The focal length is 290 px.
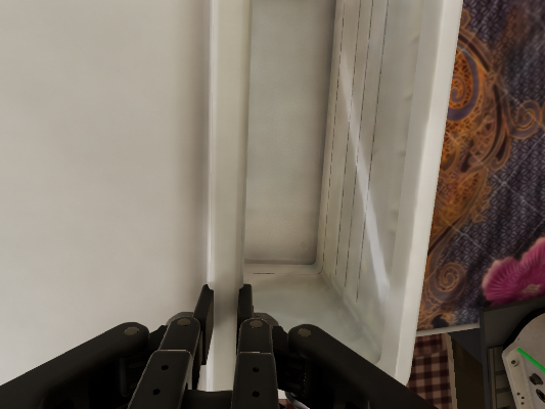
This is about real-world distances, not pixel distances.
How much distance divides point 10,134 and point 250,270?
395mm

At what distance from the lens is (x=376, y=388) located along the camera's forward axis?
0.09 m

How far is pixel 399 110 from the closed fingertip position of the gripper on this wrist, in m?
0.22

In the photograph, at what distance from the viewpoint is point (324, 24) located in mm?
470

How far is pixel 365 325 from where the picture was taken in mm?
321

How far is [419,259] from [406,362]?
0.298 feet

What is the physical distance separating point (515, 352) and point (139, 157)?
27.95 inches

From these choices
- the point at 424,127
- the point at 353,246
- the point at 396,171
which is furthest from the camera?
the point at 353,246

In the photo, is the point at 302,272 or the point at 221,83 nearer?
the point at 221,83

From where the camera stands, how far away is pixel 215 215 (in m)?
0.14

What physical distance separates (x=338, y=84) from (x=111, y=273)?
40.5cm

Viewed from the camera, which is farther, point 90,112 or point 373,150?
point 373,150

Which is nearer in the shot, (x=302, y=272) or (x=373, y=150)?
(x=373, y=150)

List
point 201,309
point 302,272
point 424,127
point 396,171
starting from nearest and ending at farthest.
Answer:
1. point 201,309
2. point 424,127
3. point 396,171
4. point 302,272

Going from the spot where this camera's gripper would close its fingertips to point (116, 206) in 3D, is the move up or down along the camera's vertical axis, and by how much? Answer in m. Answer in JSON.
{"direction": "up", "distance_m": 0.053}

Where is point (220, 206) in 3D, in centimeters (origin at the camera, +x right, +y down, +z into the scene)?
(-2.5, 0.1, 14.1)

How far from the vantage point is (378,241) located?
0.30 m

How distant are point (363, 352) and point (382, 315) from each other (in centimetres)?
5.1

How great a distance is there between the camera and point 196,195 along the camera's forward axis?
14.9 cm

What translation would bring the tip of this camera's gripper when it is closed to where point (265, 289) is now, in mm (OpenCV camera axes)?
(14, 71, 268)

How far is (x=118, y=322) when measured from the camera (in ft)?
0.52

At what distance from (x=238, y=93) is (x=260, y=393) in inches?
4.53

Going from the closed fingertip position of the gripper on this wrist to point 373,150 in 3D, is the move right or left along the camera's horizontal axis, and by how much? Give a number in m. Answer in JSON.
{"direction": "right", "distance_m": 0.130}

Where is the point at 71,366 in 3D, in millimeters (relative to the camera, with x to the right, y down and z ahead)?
(-62, 50, 86)

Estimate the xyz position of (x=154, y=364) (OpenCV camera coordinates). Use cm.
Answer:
(-3.5, 4.7, 8.4)

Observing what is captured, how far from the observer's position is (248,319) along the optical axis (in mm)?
119

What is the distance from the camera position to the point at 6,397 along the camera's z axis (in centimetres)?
7.3
